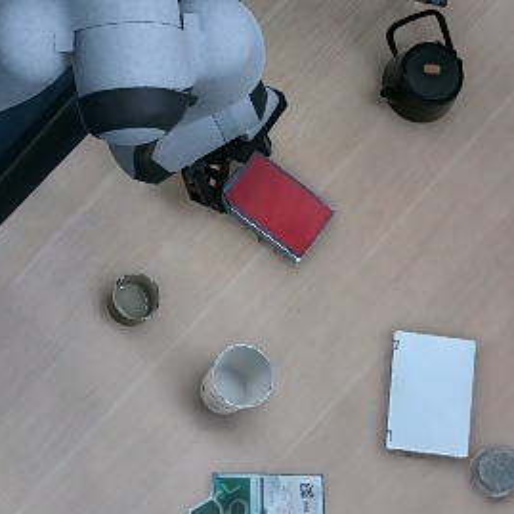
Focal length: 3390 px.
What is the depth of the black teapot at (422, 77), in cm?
409.7
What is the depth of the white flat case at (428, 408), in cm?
407.9
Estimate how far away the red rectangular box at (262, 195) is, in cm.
400.3
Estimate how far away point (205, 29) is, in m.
3.371
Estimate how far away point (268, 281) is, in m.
3.998
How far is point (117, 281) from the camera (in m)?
3.914
